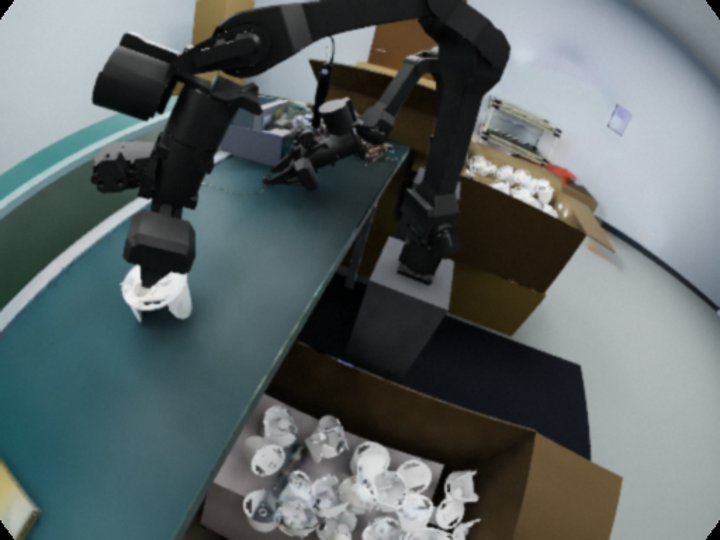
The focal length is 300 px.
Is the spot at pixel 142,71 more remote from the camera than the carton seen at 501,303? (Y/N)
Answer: N
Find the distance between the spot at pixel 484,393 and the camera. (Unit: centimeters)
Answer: 119.1
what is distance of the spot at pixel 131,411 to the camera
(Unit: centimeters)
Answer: 24.9
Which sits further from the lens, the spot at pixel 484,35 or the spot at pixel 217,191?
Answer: spot at pixel 217,191
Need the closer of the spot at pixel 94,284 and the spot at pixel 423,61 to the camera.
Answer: spot at pixel 94,284
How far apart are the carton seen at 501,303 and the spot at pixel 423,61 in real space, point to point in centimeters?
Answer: 117.5
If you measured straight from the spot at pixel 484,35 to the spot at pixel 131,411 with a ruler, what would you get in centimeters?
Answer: 55.4
